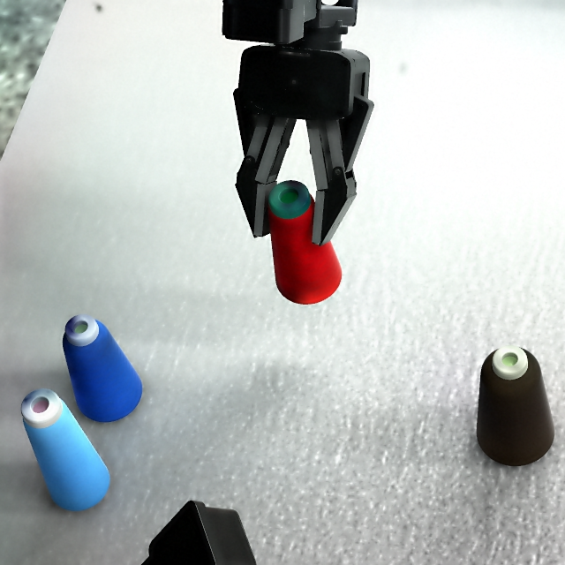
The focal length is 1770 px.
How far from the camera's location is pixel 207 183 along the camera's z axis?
1.448 m

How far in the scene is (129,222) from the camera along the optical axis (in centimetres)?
143.7

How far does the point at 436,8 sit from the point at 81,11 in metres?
0.317

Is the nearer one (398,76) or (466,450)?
(466,450)

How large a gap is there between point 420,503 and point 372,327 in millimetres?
154

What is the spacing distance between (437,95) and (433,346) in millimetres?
245

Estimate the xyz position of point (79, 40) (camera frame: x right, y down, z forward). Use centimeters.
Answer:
(-17.9, -21.3, 156.1)

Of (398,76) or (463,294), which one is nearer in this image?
(463,294)

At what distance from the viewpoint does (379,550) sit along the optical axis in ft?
4.063

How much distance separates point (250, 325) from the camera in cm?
136.2

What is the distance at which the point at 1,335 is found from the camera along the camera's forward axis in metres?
1.392

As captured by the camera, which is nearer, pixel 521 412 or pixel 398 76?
pixel 521 412

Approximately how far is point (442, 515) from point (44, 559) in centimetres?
28.7

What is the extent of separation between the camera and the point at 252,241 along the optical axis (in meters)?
1.408

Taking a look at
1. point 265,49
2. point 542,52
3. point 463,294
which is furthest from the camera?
point 542,52

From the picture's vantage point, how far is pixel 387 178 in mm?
1423

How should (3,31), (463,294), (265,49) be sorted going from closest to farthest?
(265,49) → (463,294) → (3,31)

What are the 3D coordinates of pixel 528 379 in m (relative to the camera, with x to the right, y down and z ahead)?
(0.165, 0.065, 1.192)

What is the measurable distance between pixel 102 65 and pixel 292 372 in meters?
0.368

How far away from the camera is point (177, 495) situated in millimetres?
1287

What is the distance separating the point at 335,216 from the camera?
1222 millimetres

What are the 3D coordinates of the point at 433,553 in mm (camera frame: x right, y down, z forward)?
(104, 188, 1231)

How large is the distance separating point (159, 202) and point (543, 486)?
0.403 m
